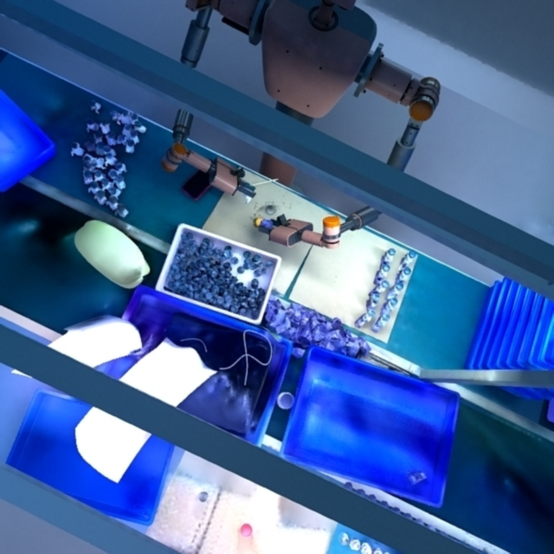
### Can you tell how far the point at (354,370) is from the camera?
A. 6 feet
B. 50 feet
C. 11 feet
D. 24 feet
A

### Where along the depth axis is the pale pink tray seen at (222,241), counting from the camera?
A. 6 feet
B. 9 feet
A

### Determine the distance from the light green bag seen at (103,252) to the empty blue tray seen at (397,413).
A. 2 feet
B. 4 feet
B

### In the actual world, the point at (3,490) is how far from the pale pink tray seen at (222,241)?
A. 2 feet
B. 3 feet
B

### Is the point at (382,80) more than 10 feet from where the picture was taken?
A. Yes
B. No
B

### Please tell me whether the point at (363,28) or the light green bag seen at (103,252) is farther from the camera.
A. the point at (363,28)
B. the light green bag seen at (103,252)
B

### Checking: how far is the empty blue tray seen at (397,413) from my camera right now?
A. 3 feet
B. 5 feet
B

